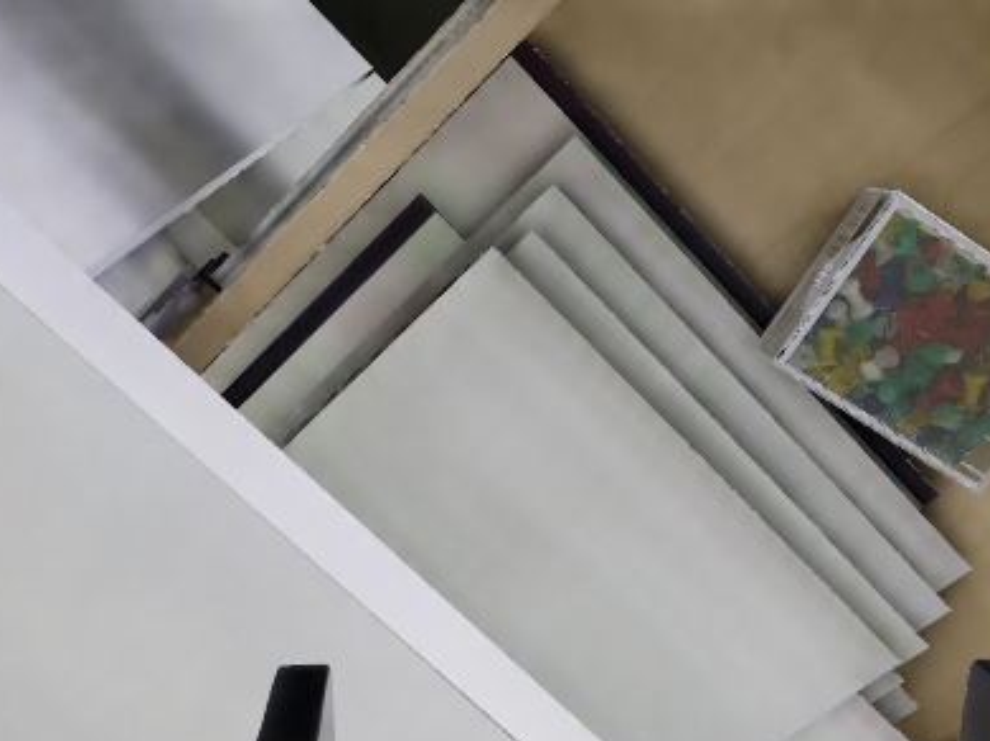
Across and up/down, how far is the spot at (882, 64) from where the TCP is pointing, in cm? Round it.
12 cm to the right, then 10 cm up
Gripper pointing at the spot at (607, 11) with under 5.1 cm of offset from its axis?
Nope
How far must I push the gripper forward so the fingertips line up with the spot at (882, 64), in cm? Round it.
About 25 cm
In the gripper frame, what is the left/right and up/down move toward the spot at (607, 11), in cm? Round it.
3 cm to the right, then 12 cm up
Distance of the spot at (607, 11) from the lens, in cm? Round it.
About 38 cm
